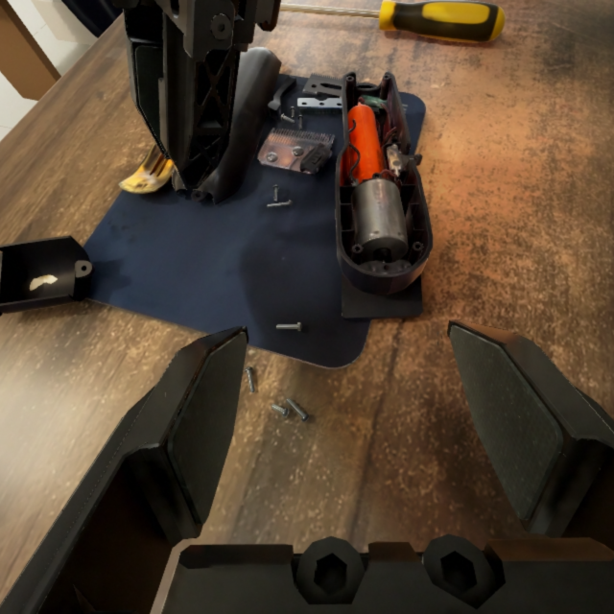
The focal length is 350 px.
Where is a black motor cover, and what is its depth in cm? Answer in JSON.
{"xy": [37, 260], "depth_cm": 20.2}
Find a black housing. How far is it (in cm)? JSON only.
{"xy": [378, 267], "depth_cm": 16.7}
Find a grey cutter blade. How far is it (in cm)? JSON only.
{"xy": [331, 82], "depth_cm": 26.8}
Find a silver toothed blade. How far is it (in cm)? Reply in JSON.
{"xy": [287, 141], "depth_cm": 24.2}
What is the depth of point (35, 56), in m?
1.278
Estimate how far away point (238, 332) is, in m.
0.102
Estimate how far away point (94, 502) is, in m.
0.048
